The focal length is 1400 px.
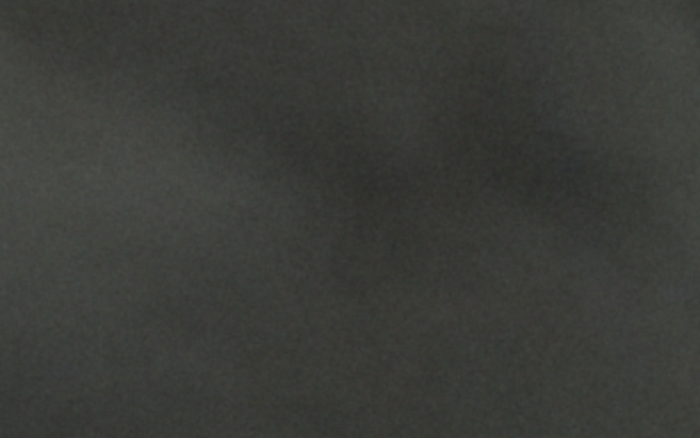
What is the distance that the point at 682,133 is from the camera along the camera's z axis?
0.933ft

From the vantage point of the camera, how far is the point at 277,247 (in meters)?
0.28

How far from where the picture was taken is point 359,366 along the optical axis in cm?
29.4

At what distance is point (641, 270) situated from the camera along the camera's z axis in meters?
0.29

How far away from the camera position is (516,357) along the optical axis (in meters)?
0.30

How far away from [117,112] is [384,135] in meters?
0.05

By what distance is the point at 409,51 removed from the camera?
0.27m

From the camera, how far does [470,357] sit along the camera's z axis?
0.971ft

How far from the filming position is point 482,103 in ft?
0.92

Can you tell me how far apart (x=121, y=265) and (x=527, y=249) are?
8.3cm

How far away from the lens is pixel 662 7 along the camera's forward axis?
27.6 cm

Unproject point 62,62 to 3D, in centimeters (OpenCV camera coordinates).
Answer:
(-5.6, -3.0, 26.9)

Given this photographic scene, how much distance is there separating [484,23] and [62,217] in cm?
9.2

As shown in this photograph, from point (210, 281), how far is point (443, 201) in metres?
0.05

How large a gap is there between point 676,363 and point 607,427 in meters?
0.02

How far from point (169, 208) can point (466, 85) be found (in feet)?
0.21

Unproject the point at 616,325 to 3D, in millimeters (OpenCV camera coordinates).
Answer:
(56, 22, 297)

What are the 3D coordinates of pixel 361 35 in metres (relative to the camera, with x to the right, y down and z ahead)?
(0.002, -0.036, 0.272)
